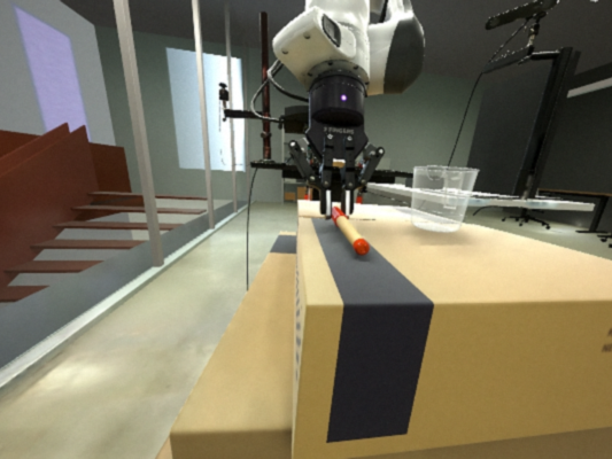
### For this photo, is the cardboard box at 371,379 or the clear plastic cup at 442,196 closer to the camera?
The cardboard box is closer.

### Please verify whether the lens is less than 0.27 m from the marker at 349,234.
Yes.

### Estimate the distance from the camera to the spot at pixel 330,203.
About 0.274 m.

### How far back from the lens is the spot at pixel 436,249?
0.205 m.

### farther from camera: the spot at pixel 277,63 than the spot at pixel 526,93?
No.

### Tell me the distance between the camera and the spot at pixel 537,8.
Looks like 0.563 m.

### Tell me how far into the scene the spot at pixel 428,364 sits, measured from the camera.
The depth is 0.119 m.

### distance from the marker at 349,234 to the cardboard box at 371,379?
Roughly 0.115 m in a straight line.

